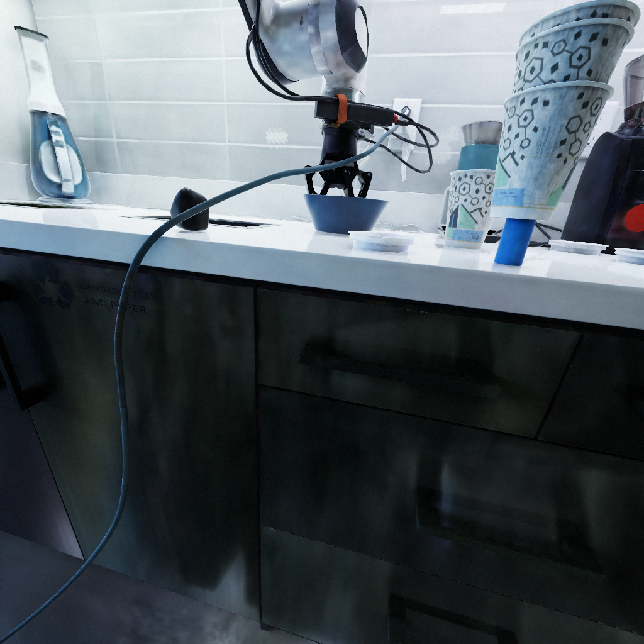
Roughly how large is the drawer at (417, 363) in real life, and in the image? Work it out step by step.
Physical size ≈ 35.3 cm
Edge pixels: (257, 342), (558, 383)
Size in pixels = √((558 − 257)² + (383 − 342)²) = 304 px
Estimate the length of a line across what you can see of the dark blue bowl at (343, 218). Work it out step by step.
Physical size ≈ 14.0 cm
Edge pixels: (308, 212), (379, 218)
Size in pixels = √((379 − 308)² + (218 − 212)²) = 71 px
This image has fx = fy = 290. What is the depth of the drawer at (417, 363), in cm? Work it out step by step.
Distance = focal length × physical size / size in pixels = 290 × 35.3 / 304 = 33.7 cm
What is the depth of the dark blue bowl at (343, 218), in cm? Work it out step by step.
Distance = focal length × physical size / size in pixels = 290 × 14.0 / 71 = 57.2 cm
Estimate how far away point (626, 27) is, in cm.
24.0
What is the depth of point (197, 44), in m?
0.800
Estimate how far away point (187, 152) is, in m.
0.910
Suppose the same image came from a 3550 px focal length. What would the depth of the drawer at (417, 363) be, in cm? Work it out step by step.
Distance = focal length × physical size / size in pixels = 3550 × 35.3 / 304 = 412.2 cm
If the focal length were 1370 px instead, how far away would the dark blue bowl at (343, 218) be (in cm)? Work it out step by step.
Distance = focal length × physical size / size in pixels = 1370 × 14.0 / 71 = 270.1 cm
